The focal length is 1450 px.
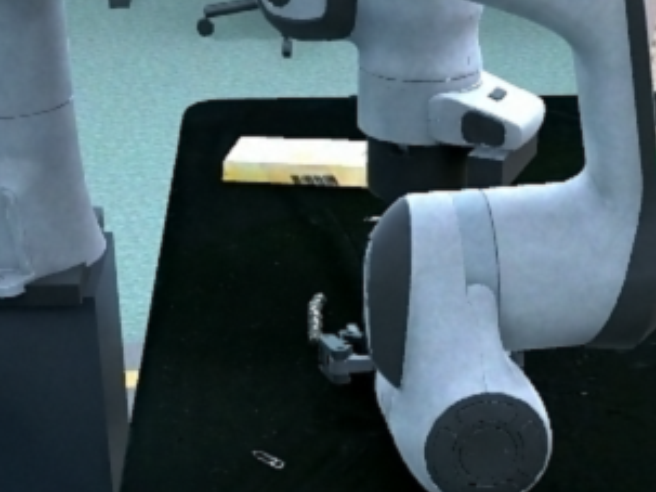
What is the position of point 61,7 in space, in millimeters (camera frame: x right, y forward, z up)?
(-215, 1193, 192)

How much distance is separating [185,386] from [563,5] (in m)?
0.476

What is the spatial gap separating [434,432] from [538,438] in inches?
2.26

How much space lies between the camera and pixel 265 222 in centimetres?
137.2

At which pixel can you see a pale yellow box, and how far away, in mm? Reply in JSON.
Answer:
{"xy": [250, 150], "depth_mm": 1486}

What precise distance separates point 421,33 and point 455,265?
0.244 meters

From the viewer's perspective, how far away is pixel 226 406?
105.5 centimetres

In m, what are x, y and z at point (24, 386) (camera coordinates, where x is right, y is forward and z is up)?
(-0.264, 1.265, -0.123)

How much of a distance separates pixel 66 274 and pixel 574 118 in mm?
670

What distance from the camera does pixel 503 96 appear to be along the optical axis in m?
1.019

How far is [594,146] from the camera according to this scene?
0.796 metres

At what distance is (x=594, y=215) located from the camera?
0.807 meters

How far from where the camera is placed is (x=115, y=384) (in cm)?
134.9

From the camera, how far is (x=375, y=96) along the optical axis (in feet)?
3.330

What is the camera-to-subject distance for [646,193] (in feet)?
2.609
